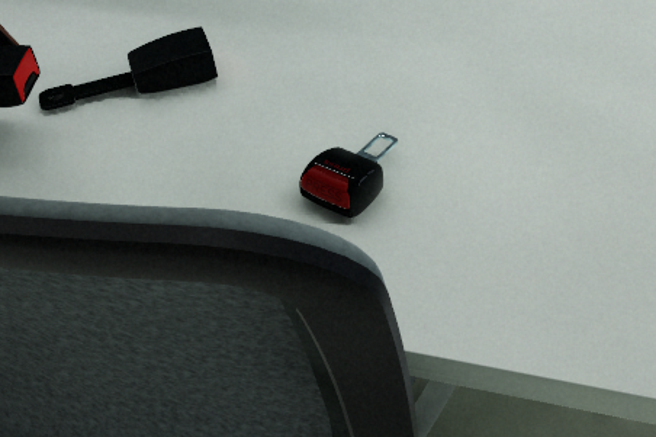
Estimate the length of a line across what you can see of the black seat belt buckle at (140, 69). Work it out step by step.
Physical size ≈ 16.0 cm
Edge pixels: (39, 95), (211, 52)
Size in the image = √((211 - 39)² + (95 - 52)²) = 177 px
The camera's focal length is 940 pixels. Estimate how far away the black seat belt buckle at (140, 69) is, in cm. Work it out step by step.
Depth = focal length × physical size / size in the image = 940 × 16.0 / 177 = 85.0 cm
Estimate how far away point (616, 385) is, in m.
0.570
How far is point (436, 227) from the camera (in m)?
0.685
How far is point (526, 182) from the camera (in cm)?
71.7
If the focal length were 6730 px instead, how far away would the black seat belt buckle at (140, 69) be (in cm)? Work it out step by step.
Depth = focal length × physical size / size in the image = 6730 × 16.0 / 177 = 608.4 cm
